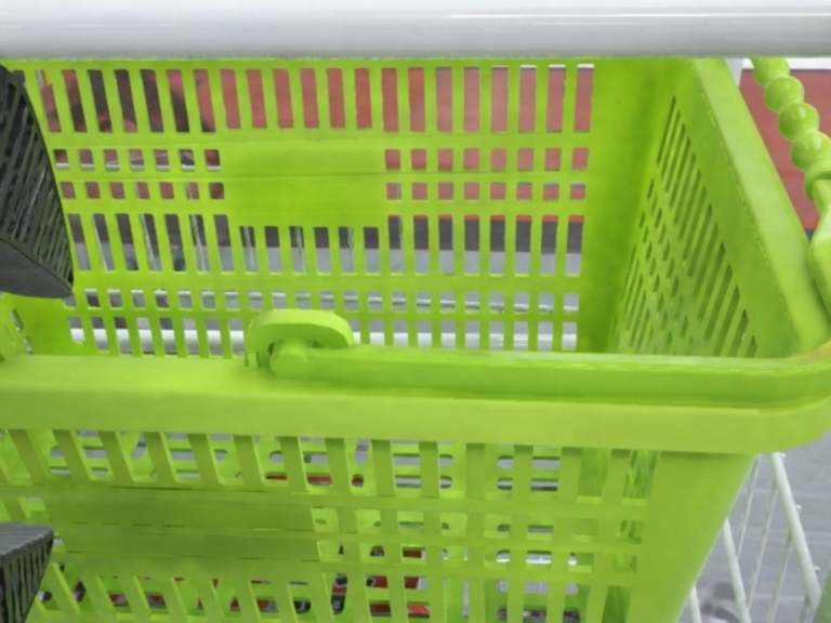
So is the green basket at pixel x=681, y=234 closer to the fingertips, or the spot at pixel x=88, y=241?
The green basket.

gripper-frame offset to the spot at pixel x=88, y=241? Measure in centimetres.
Left 11.2 cm, up 9.1 cm, forward 26.7 cm.

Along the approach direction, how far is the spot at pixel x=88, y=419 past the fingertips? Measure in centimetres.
About 3.9 cm.

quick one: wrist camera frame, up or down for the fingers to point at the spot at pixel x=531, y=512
Down.

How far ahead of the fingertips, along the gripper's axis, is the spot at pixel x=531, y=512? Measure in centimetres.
About 8.3 cm.

